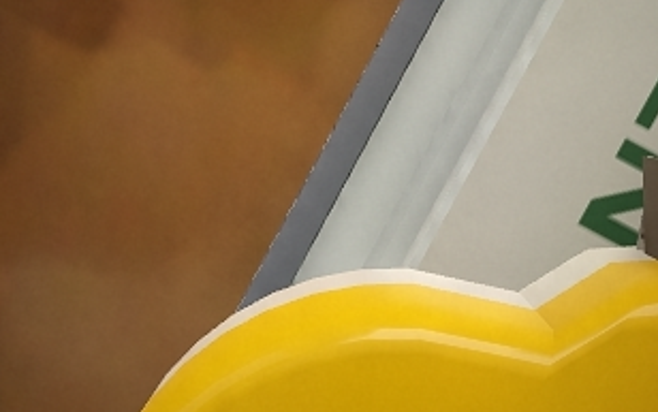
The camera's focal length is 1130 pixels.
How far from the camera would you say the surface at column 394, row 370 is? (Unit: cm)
10 cm
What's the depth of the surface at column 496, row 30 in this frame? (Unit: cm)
20 cm
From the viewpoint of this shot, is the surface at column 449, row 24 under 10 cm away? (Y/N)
N
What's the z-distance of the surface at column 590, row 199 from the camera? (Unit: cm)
17 cm
